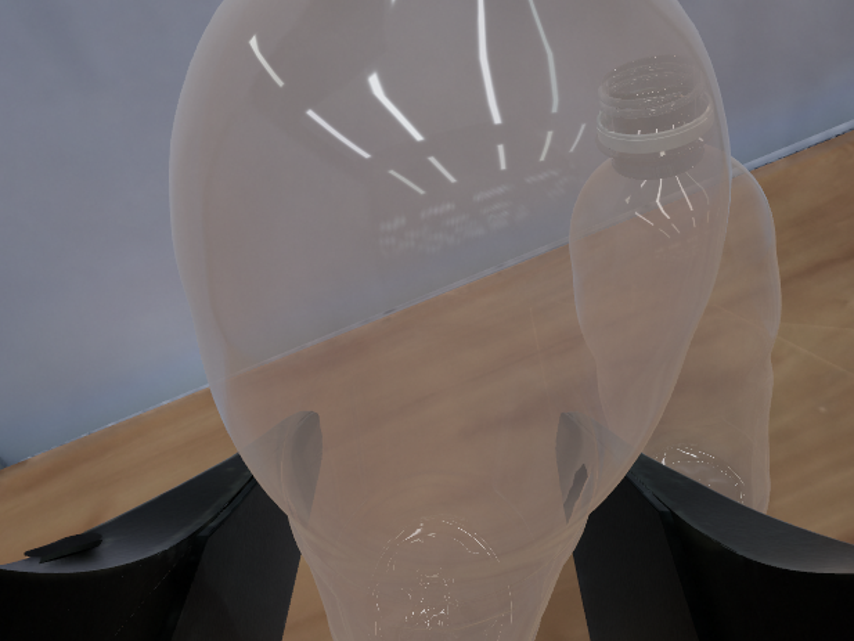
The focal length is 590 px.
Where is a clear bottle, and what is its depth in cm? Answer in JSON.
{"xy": [510, 107], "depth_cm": 4.0}
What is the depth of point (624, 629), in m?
0.097
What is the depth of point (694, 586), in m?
0.075
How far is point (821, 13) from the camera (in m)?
0.445
